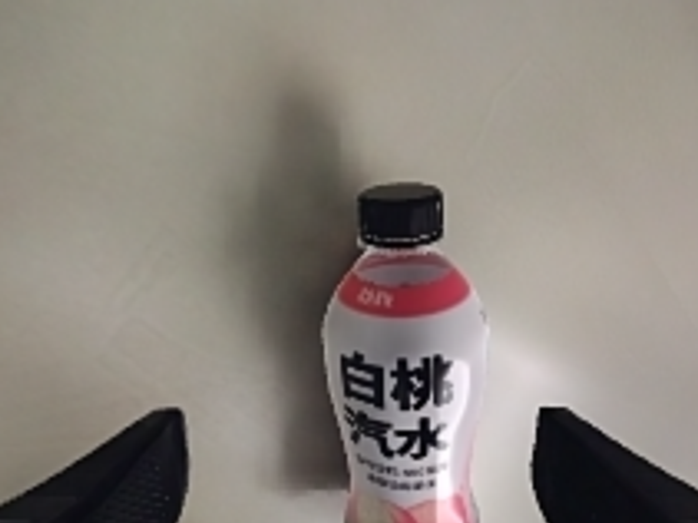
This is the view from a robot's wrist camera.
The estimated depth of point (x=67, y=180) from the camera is 16.5 centimeters.
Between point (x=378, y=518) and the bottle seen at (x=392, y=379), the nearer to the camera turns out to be the bottle seen at (x=392, y=379).
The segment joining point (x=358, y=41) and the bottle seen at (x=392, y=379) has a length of 12.8 centimeters.
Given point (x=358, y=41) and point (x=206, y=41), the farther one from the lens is point (x=358, y=41).
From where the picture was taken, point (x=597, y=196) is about 30.0 centimeters away.
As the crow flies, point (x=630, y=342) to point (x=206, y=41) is 35.0 centimeters.
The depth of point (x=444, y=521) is 21.1 centimeters.
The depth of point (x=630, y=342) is 36.9 centimeters.
